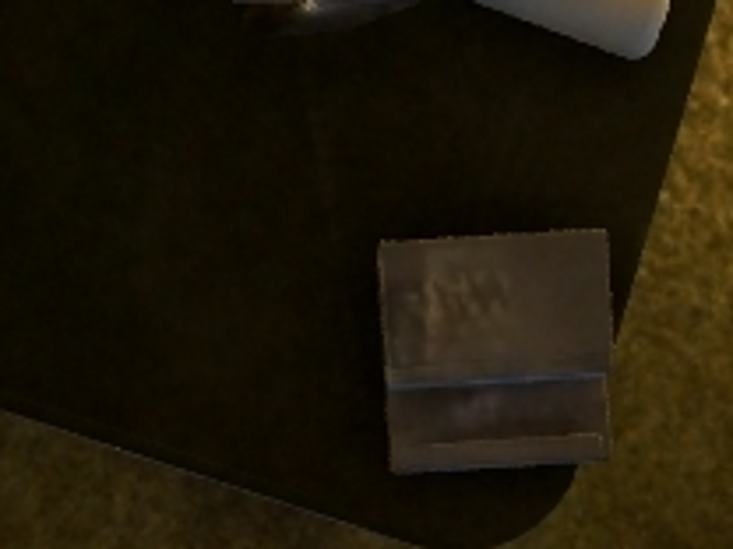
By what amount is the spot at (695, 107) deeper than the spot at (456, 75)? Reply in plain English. Depth difference is 841 millimeters.
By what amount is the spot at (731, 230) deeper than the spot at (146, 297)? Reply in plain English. Depth difference is 830 millimeters.
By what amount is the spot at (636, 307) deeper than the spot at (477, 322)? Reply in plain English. Depth difference is 832 millimeters.
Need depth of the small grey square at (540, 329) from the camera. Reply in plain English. It's about 245 millimeters away.
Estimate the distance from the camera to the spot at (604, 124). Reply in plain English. About 271 millimeters from the camera.
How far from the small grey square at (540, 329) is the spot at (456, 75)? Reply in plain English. They're about 61 millimeters apart.
